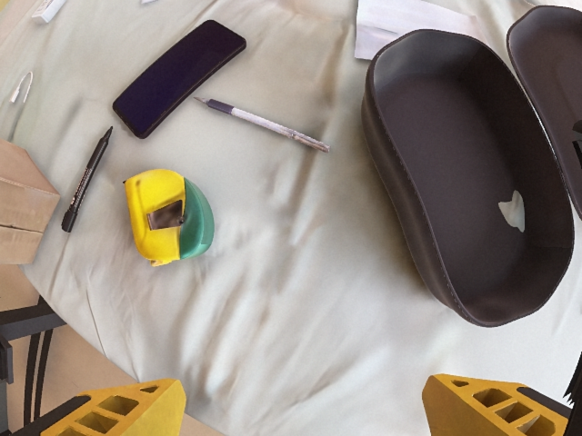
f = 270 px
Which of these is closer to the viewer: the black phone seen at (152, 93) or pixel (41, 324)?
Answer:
the black phone seen at (152, 93)
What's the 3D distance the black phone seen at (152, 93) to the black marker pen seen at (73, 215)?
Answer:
17.0 cm
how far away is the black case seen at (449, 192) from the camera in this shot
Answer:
25.7 cm
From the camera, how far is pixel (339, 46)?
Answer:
28.2 cm
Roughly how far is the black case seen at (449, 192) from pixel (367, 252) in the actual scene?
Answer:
11.3 cm
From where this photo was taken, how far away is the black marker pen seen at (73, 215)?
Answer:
24.7 cm
